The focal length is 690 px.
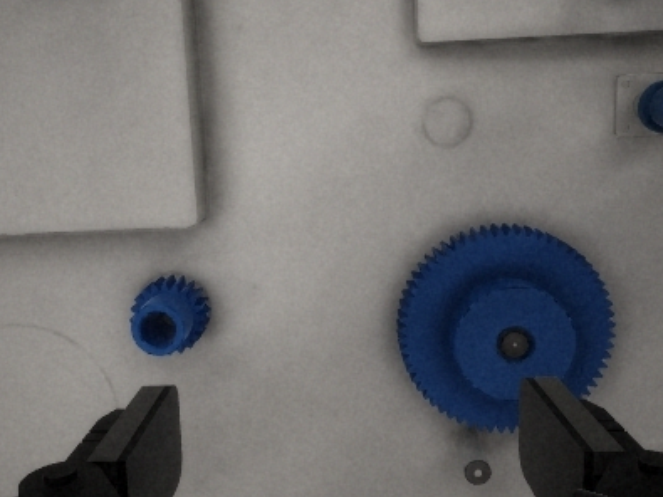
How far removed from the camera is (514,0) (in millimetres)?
187

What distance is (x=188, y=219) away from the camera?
195 millimetres

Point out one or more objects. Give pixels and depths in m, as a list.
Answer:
- small blue gear (168, 340): 0.201 m
- large blue gear (477, 309): 0.191 m

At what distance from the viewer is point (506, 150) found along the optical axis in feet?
0.67

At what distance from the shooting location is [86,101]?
18.9 centimetres

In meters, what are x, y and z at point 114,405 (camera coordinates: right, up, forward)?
(-0.069, -0.050, 0.221)

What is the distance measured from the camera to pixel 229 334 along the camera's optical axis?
0.707ft

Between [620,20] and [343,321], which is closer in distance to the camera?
[620,20]

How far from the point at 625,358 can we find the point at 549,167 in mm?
64

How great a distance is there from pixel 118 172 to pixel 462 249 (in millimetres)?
100

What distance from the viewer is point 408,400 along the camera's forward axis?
0.717ft

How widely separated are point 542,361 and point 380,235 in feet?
0.19

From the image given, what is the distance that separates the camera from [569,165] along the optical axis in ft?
0.67

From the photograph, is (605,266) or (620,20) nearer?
(620,20)

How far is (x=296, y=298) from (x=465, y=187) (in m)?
0.06

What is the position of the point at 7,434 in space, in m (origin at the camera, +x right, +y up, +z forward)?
(-0.105, -0.060, 0.223)

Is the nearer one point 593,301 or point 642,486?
point 642,486

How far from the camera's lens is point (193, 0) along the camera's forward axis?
19.6 centimetres
